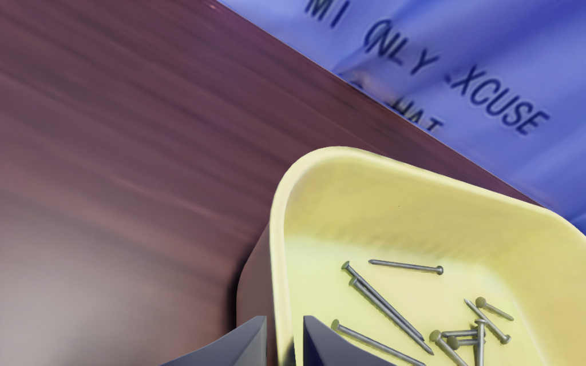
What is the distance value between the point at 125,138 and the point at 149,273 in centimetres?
7.2

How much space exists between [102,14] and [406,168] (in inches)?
8.17

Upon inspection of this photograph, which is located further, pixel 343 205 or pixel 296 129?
pixel 296 129

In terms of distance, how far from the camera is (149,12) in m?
0.240

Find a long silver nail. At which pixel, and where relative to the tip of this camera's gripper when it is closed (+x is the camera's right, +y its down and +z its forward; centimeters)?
[402, 355], offset (5.8, 4.5, 8.0)

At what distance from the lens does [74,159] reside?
0.154m

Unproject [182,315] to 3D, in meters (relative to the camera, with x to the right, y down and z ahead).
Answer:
(-0.045, 0.054, 0.140)

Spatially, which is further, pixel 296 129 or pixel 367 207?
pixel 296 129

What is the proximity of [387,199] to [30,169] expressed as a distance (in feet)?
0.526

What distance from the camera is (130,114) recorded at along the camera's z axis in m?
0.183

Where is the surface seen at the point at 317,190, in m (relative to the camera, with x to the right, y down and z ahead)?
(0.011, 0.003, 0.154)

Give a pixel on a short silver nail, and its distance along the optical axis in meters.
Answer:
(437,338), 0.189 meters

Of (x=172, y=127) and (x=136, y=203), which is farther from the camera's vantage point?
(x=172, y=127)

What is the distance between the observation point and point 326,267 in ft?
0.609

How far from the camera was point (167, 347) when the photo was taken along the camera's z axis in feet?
0.429

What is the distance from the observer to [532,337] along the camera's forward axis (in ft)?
0.782

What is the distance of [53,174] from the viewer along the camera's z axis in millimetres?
146

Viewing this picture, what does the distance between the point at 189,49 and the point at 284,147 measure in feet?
0.318

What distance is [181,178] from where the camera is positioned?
0.177 m
